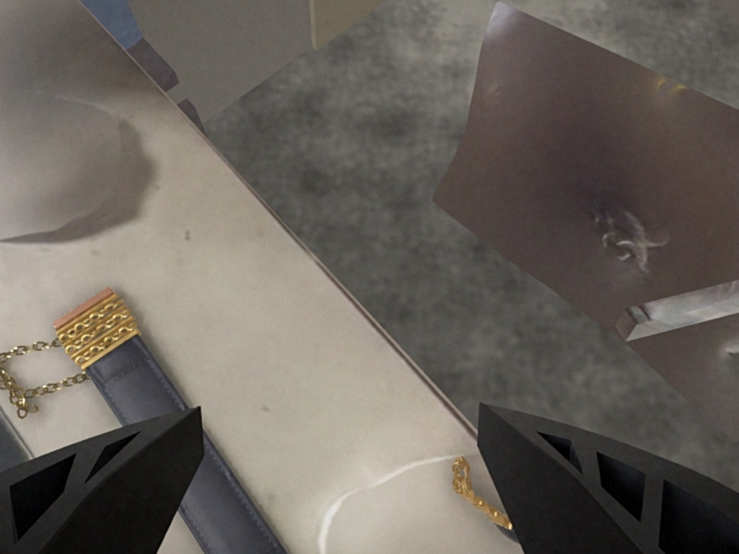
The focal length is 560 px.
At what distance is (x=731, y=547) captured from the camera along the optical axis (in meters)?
0.072

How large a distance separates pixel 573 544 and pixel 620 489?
13 millimetres

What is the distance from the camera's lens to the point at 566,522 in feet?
0.267

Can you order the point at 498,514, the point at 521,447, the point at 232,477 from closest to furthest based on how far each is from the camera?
the point at 521,447
the point at 498,514
the point at 232,477

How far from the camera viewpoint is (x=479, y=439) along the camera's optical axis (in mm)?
120

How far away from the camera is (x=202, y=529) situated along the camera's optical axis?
28.4cm

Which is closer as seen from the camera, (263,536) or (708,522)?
(708,522)

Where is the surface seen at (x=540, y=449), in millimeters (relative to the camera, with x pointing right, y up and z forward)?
(27, -28, 91)

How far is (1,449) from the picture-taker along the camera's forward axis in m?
0.294

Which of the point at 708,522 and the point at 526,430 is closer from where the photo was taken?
the point at 708,522

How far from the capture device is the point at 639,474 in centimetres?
8.2

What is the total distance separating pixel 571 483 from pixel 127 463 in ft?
0.216

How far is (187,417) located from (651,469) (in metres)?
0.081

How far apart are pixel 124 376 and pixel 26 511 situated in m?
0.236

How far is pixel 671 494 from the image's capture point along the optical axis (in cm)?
7.9

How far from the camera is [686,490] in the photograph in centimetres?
7.7

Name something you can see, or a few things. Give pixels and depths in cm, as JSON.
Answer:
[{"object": "gold chain", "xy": [25, 407], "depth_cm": 29.7}]

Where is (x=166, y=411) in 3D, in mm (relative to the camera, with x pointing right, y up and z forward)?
(-110, -73, 299)
